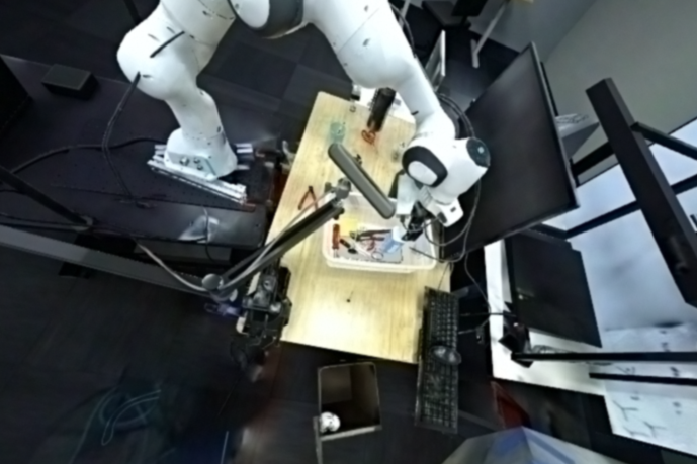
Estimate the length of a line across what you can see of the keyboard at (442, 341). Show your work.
Actual size ≈ 43.9 cm
Edge pixels: (435, 429), (446, 291)
Size in pixels = √((446 − 435)² + (429 − 291)²) = 138 px
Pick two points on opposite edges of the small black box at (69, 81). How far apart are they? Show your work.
Actual size ≈ 11.4 cm
Edge pixels: (66, 97), (73, 67)
Size in pixels = √((73 − 66)² + (97 − 67)²) = 31 px
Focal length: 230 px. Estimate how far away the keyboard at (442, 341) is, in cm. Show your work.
Depth = focal length × actual size ÷ size in pixels = 230 × 43.9 ÷ 138 = 73.2 cm
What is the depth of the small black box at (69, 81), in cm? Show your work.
Depth = focal length × actual size ÷ size in pixels = 230 × 11.4 ÷ 31 = 84.6 cm
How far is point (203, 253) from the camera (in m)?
1.325
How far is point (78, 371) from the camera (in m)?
1.165
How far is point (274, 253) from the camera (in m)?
0.408
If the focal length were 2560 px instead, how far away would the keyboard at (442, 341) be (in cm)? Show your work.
Depth = focal length × actual size ÷ size in pixels = 2560 × 43.9 ÷ 138 = 814.4 cm
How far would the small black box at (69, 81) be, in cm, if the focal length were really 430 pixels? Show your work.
Depth = focal length × actual size ÷ size in pixels = 430 × 11.4 ÷ 31 = 158.1 cm
